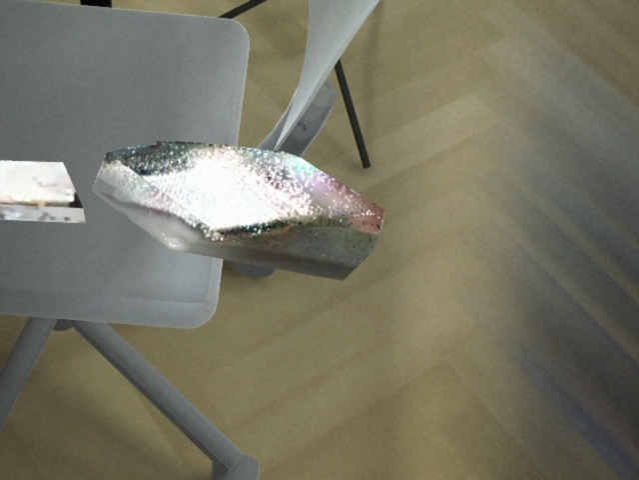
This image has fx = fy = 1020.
the grey chair at x=346, y=15 z distance from camera (inches):
33.4
pixel x=35, y=147–the grey chair at x=346, y=15 distance (inches):
14.7
depth to pixel x=233, y=142 (inches):
42.5
nearer the camera, pixel x=259, y=236 or pixel x=35, y=147:
pixel x=259, y=236
range to pixel x=128, y=244 (inches):
38.1
